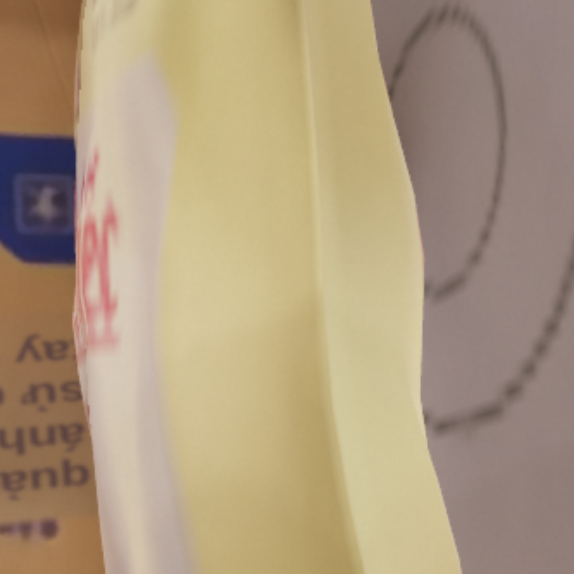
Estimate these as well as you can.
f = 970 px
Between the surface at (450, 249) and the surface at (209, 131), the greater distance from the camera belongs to the surface at (450, 249).
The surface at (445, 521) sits 7.8 cm from the camera.
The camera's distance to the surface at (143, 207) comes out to 9.0 cm.
